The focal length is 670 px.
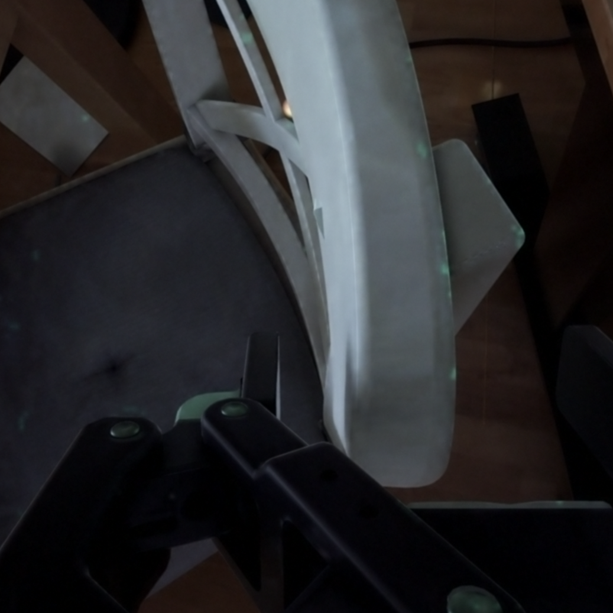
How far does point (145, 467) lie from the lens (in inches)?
4.23

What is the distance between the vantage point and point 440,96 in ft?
3.664

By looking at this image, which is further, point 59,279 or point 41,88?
point 41,88

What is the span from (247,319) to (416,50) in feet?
2.443

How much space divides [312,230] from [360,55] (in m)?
0.278

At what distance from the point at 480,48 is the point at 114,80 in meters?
0.696

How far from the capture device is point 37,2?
53.7 cm

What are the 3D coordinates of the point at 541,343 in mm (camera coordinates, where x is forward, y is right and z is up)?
(863, 295, -46)

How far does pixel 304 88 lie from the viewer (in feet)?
0.689

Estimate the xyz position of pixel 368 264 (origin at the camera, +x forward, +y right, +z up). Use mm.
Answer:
(143, 13, 9)

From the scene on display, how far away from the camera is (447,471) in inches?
39.25

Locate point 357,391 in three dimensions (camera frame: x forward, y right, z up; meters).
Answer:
(0.137, 0.010, -0.017)

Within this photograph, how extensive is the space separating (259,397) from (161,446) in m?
0.023

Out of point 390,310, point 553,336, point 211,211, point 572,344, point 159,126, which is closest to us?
point 390,310

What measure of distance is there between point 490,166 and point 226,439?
88.4cm

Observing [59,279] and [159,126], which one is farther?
[159,126]

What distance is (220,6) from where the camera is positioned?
37.6cm

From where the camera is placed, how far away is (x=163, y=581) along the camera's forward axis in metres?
0.577

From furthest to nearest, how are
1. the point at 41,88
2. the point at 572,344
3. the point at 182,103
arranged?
the point at 41,88
the point at 182,103
the point at 572,344

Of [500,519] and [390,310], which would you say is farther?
[390,310]

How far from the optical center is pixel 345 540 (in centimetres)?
8.2

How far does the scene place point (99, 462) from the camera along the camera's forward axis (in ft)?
0.340

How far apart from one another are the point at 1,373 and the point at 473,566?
635 mm
